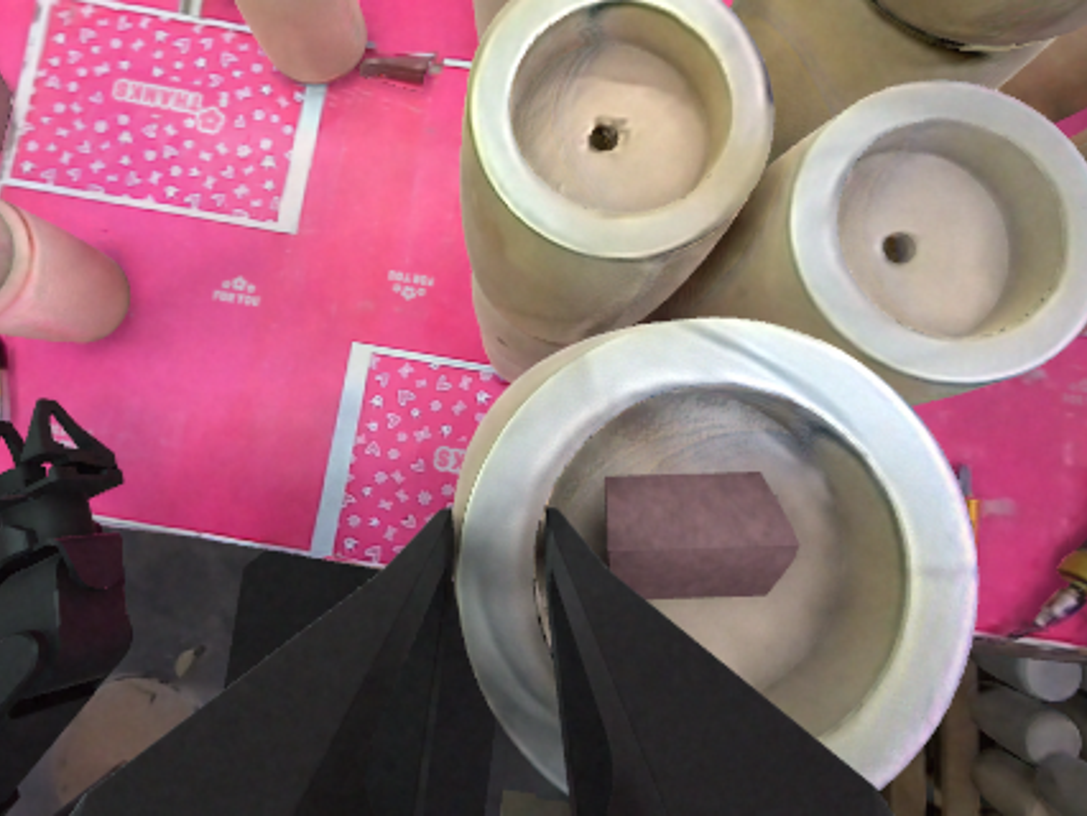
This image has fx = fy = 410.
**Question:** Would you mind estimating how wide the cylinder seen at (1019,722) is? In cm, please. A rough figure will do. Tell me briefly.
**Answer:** The cylinder seen at (1019,722): about 13 centimeters.

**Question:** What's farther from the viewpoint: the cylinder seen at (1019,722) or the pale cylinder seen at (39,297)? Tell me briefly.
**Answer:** The cylinder is more distant.

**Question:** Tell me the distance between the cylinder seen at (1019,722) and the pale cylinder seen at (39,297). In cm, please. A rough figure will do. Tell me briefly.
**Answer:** About 195 centimeters, straight-line.

